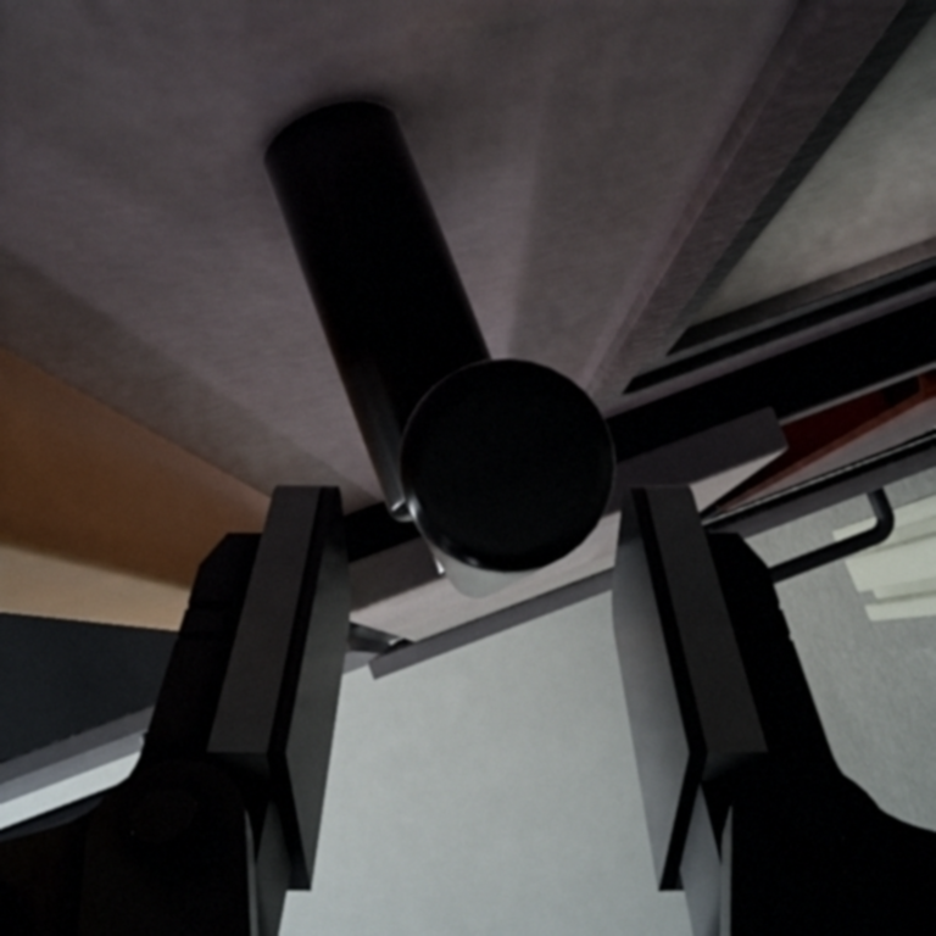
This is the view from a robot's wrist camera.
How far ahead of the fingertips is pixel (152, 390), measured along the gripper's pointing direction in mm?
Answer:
Around 30 millimetres to go.
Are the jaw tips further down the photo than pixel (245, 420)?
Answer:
Yep.
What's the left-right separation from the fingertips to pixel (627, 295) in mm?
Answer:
From here, 26 millimetres to the right.
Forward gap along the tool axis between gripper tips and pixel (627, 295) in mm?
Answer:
Something like 79 millimetres.
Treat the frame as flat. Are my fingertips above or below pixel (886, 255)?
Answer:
In the frame, the fingertips are below pixel (886, 255).
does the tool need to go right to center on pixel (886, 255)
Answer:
yep
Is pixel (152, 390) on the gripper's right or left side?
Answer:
Should be left.
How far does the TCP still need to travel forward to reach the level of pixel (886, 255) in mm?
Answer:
165 millimetres or so.
